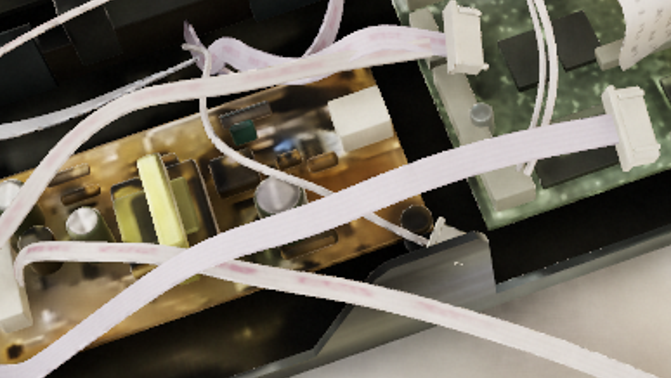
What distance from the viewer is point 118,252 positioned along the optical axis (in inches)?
10.19

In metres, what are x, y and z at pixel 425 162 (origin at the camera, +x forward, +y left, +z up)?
(0.243, -0.015, 0.004)

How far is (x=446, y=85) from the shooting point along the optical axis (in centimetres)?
28.4

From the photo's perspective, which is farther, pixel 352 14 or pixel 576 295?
pixel 352 14

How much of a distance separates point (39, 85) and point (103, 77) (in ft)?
0.044

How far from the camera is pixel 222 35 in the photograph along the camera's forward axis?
31.2 cm

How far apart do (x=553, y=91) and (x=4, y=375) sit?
0.361 feet

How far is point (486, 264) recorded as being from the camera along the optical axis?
0.848ft

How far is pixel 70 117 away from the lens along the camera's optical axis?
30.2cm

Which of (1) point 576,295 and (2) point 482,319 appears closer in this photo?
(2) point 482,319

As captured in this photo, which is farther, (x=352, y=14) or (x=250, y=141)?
(x=352, y=14)

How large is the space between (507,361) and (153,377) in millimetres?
65

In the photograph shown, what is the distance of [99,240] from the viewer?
272mm

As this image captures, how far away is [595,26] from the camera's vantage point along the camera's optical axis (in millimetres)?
292

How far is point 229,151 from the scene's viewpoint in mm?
264

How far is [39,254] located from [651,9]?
11.9cm

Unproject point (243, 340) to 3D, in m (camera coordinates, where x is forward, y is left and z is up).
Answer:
(0.275, 0.017, -0.028)
